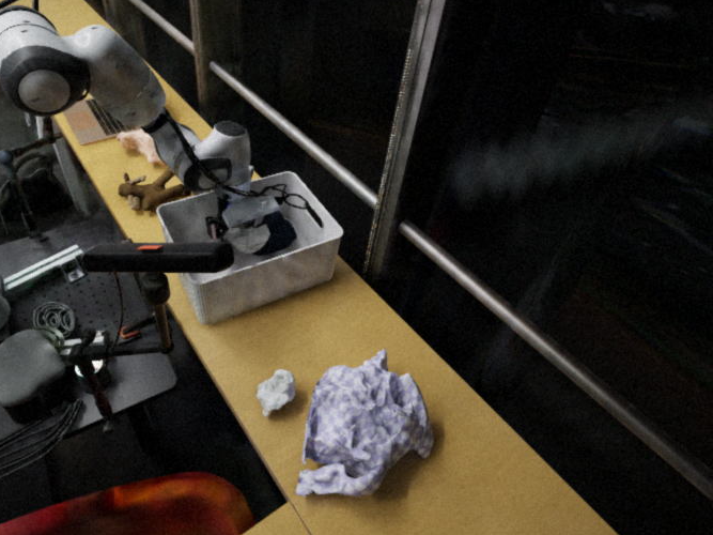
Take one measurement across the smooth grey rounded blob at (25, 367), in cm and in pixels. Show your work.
True size ≈ 18.7 cm
Edge pixels: (3, 408), (49, 326)
Apparent size = √((49 - 3)² + (408 - 326)²) = 94 px
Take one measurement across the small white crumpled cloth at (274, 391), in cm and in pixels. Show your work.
True size ≈ 8.4 cm
Edge pixels: (259, 402), (294, 378)
Apparent size = √((294 - 259)² + (402 - 378)²) = 42 px
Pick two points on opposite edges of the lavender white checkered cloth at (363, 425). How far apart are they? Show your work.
True size ≈ 25.0 cm
Edge pixels: (303, 447), (425, 404)
Apparent size = √((425 - 303)² + (447 - 404)²) = 129 px
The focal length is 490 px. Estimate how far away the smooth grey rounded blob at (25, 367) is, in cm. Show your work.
Depth = focal length · true size / apparent size = 490 · 18.7 / 94 = 97.5 cm
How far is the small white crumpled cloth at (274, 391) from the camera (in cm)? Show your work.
Depth = focal length · true size / apparent size = 490 · 8.4 / 42 = 98.0 cm
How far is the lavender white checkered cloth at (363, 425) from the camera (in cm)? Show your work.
Depth = focal length · true size / apparent size = 490 · 25.0 / 129 = 95.0 cm
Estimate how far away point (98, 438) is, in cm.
170.3
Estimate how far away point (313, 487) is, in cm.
88.4
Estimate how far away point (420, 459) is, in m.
0.962
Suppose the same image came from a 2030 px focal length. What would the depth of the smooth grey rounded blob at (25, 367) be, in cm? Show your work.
Depth = focal length · true size / apparent size = 2030 · 18.7 / 94 = 403.8 cm
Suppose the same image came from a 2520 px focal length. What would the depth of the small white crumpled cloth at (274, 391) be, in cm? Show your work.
Depth = focal length · true size / apparent size = 2520 · 8.4 / 42 = 504.0 cm
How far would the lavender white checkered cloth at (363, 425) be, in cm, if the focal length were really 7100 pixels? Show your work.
Depth = focal length · true size / apparent size = 7100 · 25.0 / 129 = 1376.0 cm
